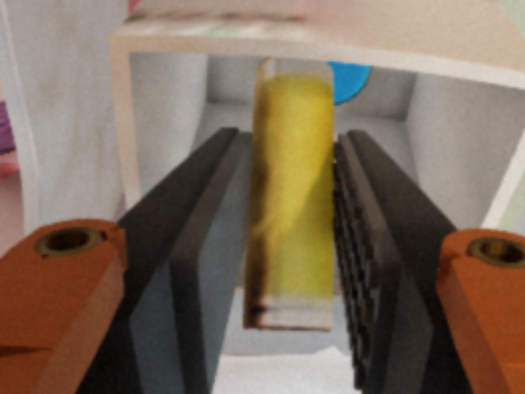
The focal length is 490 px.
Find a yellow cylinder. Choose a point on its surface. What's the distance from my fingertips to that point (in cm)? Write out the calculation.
Where the fingertips would meet: at (291, 178), depth ≈ 10.8 cm
Yellow cylinder: at (297, 291), depth ≈ 9.4 cm
Ahead = object depth - fingertip depth = 9.4 - 10.8 = -1.4 cm
Right of the fingertips ≈ 0.1 cm
Down from the fingertips ≈ 2.3 cm
Distance = √(ahead² + right² + down²) = √((-1.4)² + 0.1² + 2.3²) = 2.7 cm
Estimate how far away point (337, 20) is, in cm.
8.2
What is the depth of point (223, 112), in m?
0.179
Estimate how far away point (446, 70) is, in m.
0.077
